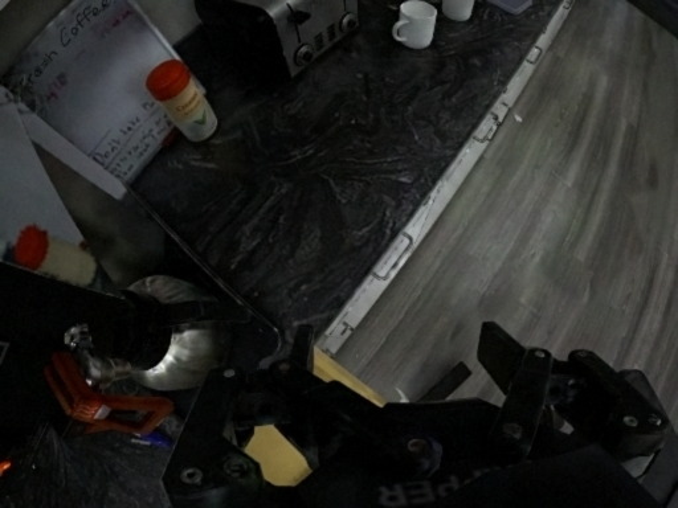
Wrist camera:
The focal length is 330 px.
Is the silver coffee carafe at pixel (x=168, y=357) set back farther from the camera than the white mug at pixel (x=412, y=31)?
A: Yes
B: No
B
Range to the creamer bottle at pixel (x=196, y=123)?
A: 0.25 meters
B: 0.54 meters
B
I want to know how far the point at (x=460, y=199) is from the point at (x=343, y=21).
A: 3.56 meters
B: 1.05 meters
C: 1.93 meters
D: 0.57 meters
B
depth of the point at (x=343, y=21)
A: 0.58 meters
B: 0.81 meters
A
